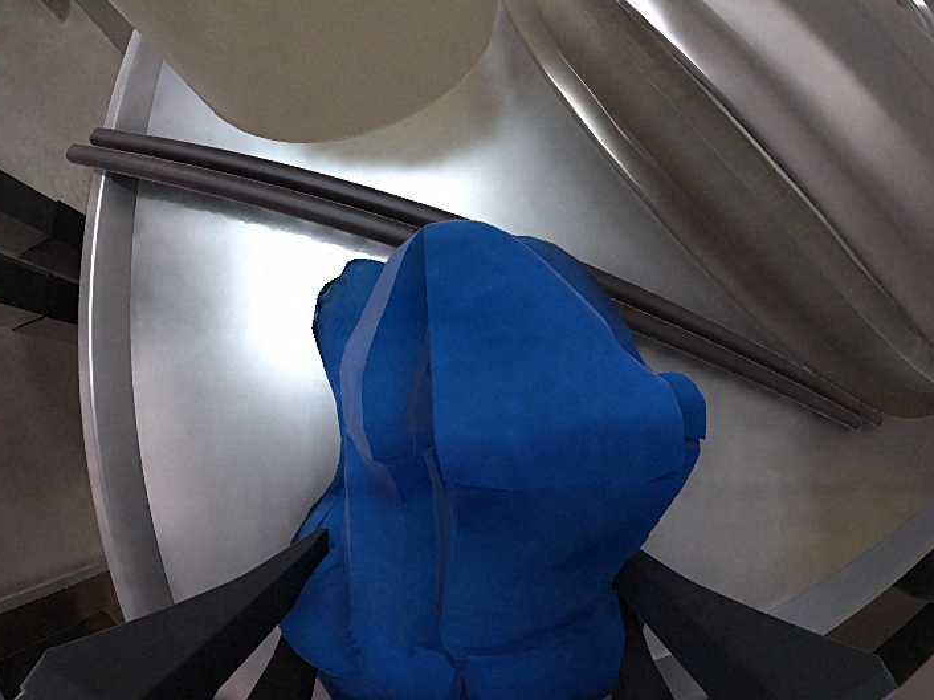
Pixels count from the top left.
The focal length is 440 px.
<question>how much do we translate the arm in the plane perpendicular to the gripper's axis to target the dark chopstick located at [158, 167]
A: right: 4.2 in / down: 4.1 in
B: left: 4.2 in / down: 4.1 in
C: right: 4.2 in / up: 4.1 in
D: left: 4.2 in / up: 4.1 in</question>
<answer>D</answer>
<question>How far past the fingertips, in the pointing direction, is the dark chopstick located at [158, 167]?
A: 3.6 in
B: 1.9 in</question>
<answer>B</answer>
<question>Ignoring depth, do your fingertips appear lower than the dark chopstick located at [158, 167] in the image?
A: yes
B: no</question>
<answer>A</answer>
